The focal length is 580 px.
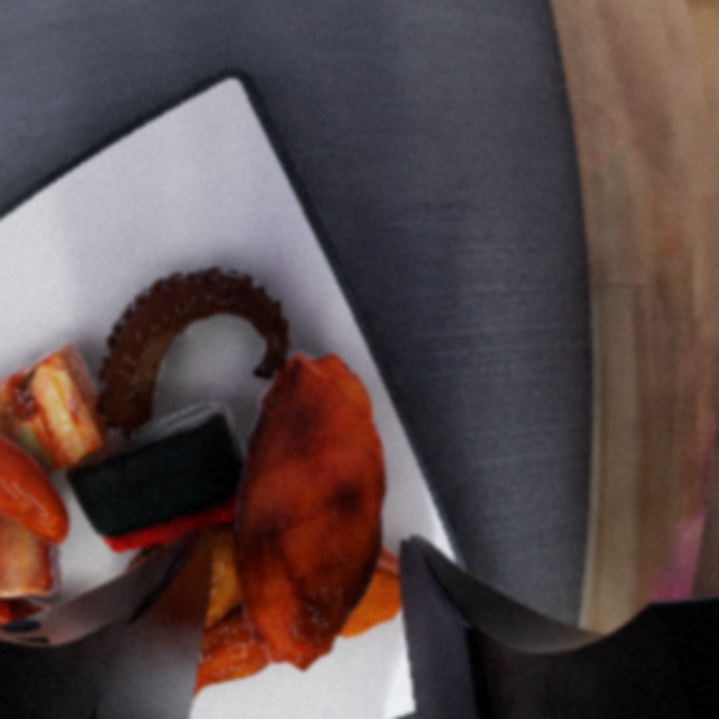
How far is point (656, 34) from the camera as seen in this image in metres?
0.153

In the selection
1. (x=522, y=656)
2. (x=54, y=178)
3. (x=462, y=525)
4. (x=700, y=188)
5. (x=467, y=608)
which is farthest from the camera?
(x=462, y=525)

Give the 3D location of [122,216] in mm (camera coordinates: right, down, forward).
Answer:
(-61, -40, 143)

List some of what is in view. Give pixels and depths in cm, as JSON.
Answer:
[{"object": "pork belly slice", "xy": [51, 388], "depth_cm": 13.9}, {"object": "orange shrimp", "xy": [8, 472], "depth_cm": 12.7}]

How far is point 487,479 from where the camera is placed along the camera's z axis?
0.199 meters

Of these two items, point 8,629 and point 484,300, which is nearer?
point 8,629

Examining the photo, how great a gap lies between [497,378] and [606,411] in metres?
0.044

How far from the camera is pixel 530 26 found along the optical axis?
0.573 feet

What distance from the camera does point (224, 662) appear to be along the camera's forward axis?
16.6 cm

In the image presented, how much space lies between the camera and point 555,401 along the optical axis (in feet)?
0.654

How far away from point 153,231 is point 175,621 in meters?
0.099

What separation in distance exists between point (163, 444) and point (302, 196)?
0.240ft

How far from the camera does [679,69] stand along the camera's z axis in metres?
0.154

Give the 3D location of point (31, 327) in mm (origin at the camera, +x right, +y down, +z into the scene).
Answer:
(-92, -13, 148)

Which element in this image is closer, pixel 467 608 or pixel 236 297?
pixel 467 608

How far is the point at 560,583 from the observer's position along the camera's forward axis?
0.706 feet

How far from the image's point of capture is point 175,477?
5.64 inches

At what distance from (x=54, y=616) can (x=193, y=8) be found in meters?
0.168
